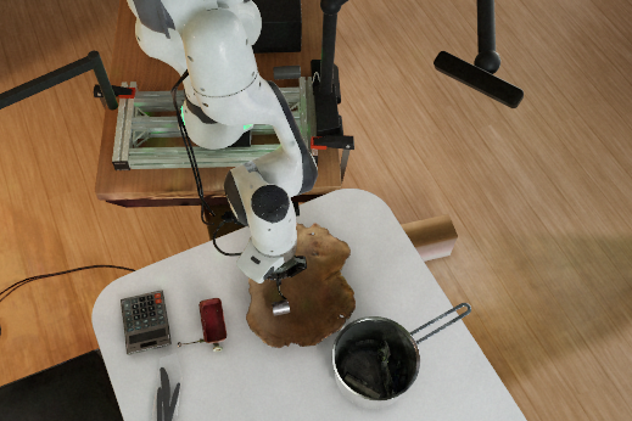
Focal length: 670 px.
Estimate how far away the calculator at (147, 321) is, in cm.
147.7
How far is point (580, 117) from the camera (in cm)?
263.6
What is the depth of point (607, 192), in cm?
246.6
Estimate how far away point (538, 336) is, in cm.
221.2
